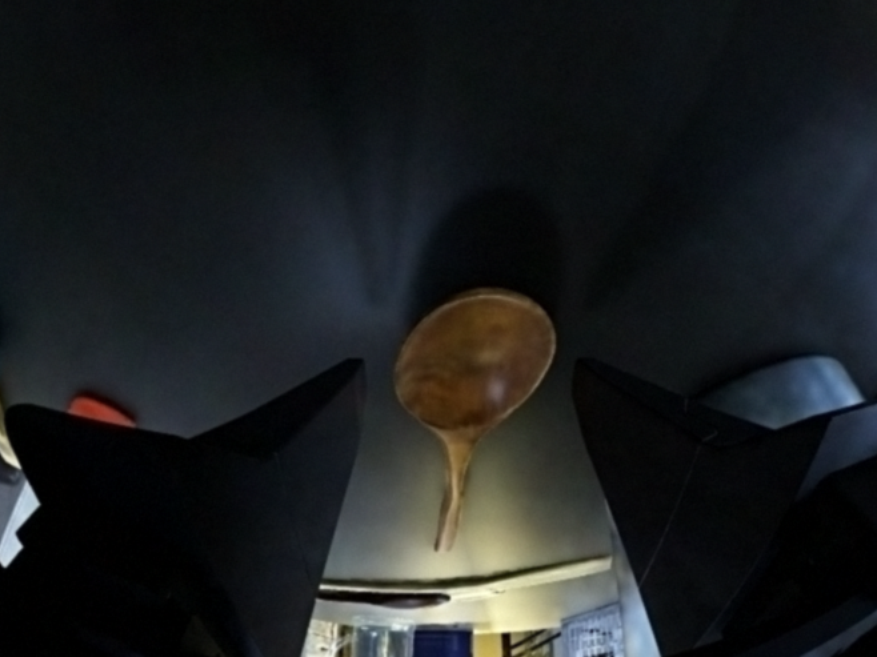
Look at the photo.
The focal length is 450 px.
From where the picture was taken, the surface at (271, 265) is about 4.2 in away.
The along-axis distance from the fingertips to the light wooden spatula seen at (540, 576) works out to 4.7 in.
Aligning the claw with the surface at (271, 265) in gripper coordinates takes 2.0 in left and 1.1 in up.
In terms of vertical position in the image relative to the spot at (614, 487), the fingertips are further up.
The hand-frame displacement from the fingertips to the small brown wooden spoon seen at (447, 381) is 0.2 in left, 0.3 in down and 0.5 in forward.
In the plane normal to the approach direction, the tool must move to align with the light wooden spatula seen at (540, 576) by 3.0 in right and 10.1 in down.
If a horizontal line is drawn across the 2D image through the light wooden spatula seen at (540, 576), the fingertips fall above it.
